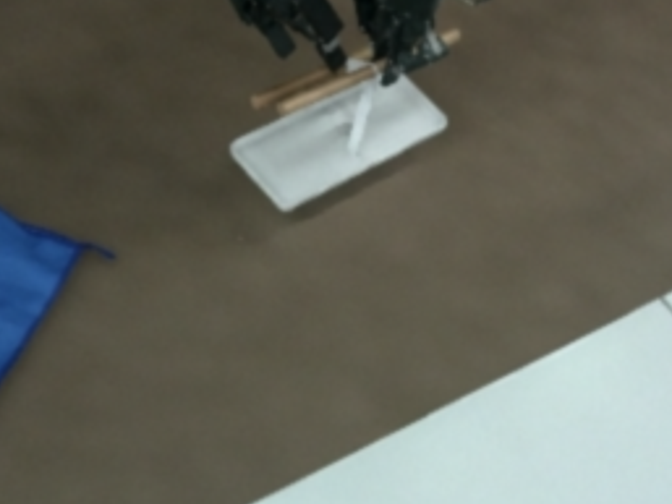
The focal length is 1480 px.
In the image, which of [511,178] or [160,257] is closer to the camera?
[160,257]

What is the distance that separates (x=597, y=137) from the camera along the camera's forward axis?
71.08 inches

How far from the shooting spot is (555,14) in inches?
75.98

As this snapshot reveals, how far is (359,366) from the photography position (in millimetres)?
1549

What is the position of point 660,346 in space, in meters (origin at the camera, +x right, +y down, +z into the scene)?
(0.360, 0.105, 1.629)

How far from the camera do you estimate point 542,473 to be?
1.508 metres

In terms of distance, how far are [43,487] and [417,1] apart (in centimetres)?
58.5

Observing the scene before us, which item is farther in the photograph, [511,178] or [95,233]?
[511,178]

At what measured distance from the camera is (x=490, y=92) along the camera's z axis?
1820 mm

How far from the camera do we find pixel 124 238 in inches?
63.10

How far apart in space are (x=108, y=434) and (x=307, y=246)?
12.40 inches

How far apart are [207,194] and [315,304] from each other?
183 mm

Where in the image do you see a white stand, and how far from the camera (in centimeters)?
(343, 110), 169.1 centimeters

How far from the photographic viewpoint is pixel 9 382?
1.477 meters

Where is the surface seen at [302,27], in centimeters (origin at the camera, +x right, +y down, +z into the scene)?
(-3.4, -22.4, 146.9)

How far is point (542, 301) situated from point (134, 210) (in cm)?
46.0

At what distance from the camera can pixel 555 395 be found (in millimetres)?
1568
